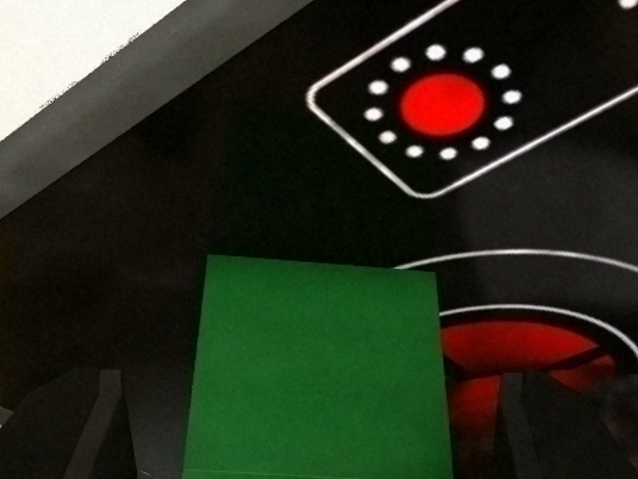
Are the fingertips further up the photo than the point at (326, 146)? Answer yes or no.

No.

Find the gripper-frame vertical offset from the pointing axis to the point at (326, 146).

1.4in up.

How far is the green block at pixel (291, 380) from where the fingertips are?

Around 0.3in.

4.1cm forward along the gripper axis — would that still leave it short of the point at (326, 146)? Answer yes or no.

No.

